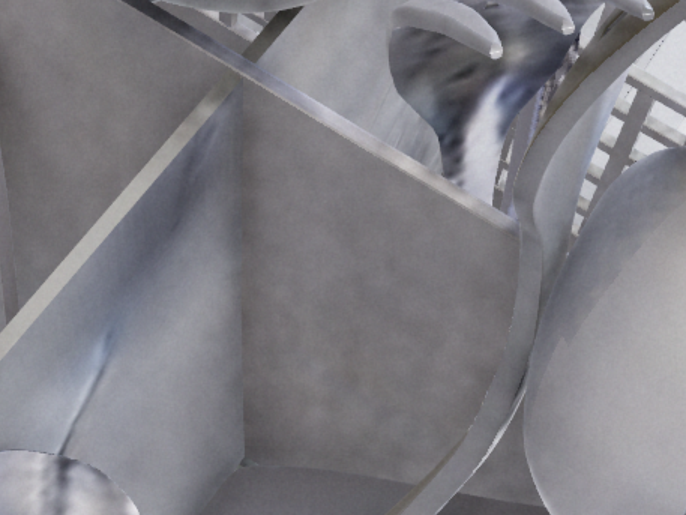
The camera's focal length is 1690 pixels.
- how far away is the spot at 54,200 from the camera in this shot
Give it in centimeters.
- approximately 23 cm
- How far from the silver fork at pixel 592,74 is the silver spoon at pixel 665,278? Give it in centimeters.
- approximately 2 cm
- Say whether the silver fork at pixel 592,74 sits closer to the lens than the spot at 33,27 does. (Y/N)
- Y
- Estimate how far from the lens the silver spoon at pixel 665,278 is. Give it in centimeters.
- approximately 14 cm
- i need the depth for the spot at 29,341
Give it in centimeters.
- approximately 16 cm
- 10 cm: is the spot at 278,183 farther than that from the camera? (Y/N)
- Y
